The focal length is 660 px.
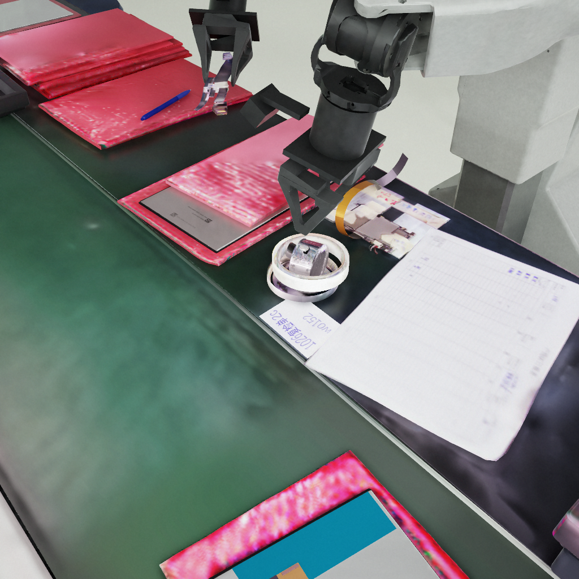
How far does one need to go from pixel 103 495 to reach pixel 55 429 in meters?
0.092

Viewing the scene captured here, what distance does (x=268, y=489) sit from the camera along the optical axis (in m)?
0.582

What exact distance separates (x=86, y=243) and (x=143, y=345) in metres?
0.205

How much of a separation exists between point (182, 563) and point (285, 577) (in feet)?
0.273

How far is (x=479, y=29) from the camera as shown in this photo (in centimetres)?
53.6

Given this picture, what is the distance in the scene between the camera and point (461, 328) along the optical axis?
0.722 meters

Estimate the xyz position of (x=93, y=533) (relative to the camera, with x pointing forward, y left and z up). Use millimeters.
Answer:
(549, 164, -204)

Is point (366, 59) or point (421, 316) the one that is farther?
point (421, 316)

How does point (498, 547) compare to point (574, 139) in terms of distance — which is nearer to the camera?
point (498, 547)

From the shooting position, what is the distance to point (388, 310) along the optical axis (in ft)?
2.425

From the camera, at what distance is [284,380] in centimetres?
67.6

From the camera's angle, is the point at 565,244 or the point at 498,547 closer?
the point at 498,547

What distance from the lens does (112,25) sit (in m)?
1.290

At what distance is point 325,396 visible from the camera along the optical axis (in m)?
0.661

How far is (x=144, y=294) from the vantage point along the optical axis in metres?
0.772

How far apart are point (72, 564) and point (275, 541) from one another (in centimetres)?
16.4

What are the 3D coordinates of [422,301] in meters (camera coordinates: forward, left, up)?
(0.755, -0.153, -0.014)
